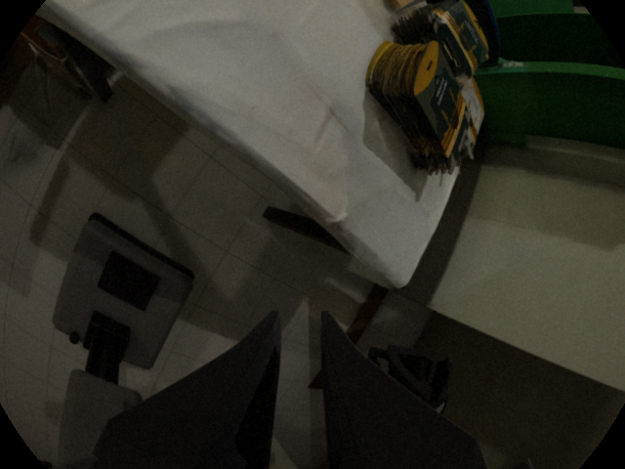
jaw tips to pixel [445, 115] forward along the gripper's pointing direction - 33.7 centimetres
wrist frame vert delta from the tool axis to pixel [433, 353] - down 18.0 centimetres
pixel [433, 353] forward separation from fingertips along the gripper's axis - 11.5 centimetres
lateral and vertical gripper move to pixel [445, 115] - right 24.3 centimetres and up 12.8 centimetres
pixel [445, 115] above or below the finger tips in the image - above
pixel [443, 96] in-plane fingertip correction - right 23.5 centimetres and up 16.3 centimetres
